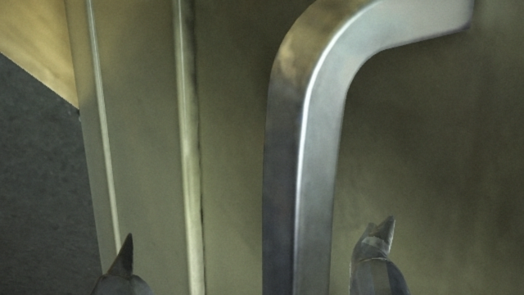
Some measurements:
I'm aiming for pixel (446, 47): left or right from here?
Pretty sure it's right.
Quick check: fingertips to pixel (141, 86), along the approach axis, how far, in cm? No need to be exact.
Something like 12 cm.
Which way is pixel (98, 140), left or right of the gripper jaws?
Pixel (98, 140)? left.
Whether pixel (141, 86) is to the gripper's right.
no
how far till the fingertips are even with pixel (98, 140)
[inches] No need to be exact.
About 7 in along the axis.
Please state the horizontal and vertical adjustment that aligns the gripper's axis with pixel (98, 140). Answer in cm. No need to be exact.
It's 7 cm left and 6 cm down.
